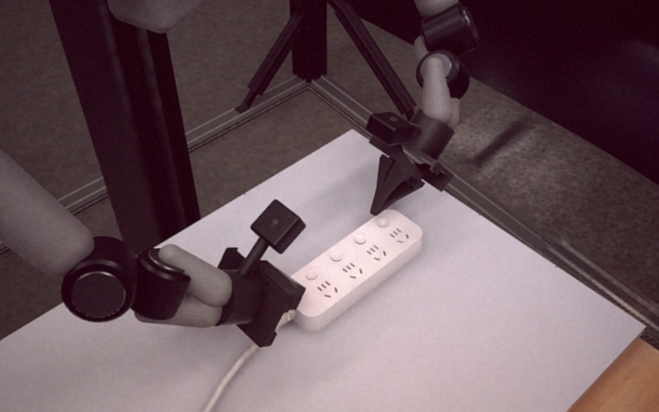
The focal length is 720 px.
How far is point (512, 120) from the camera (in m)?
2.159
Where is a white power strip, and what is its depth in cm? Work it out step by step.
Pixel: (346, 265)
Edges: (331, 248), (366, 294)
Apparent size = √((366 - 331)² + (294 - 248)²) = 58 px
True size ≈ 7.3 cm
Depth = focal length × true size / apparent size = 720 × 7.3 / 58 = 90.6 cm
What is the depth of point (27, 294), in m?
1.698
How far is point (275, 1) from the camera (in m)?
2.659
